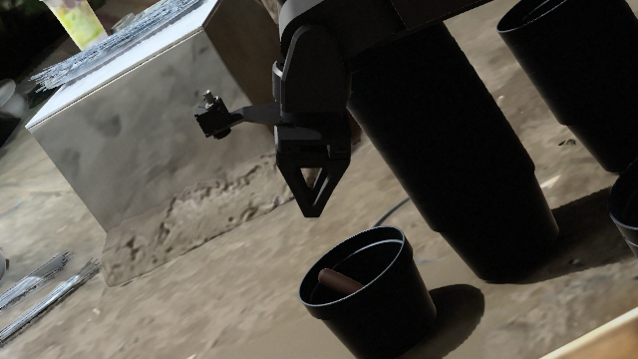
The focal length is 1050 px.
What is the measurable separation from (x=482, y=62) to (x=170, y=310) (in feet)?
2.286

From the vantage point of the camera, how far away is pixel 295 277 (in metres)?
1.528

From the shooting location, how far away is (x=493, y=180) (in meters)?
1.141

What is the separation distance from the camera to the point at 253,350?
1.405 metres

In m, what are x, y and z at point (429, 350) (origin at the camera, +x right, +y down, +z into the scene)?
(0.123, 0.191, 1.169)

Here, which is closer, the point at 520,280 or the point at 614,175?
the point at 520,280

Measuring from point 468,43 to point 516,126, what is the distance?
1.568 feet

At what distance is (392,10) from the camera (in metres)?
0.891

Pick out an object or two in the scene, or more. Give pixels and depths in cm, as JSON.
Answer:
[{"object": "black pot", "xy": [390, 312], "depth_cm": 116.6}]

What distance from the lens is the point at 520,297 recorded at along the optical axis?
1.157 metres

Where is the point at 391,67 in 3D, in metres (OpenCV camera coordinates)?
(0.076, -0.118, 1.097)

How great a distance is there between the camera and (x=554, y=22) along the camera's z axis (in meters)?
1.169

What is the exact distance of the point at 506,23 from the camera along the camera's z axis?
4.208ft

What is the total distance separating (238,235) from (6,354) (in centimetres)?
51.9

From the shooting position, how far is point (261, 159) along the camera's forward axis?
1821 mm

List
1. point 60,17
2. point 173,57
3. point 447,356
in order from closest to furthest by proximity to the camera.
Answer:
point 447,356 < point 173,57 < point 60,17

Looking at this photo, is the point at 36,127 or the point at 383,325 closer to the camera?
the point at 383,325

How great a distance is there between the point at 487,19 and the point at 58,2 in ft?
2.708
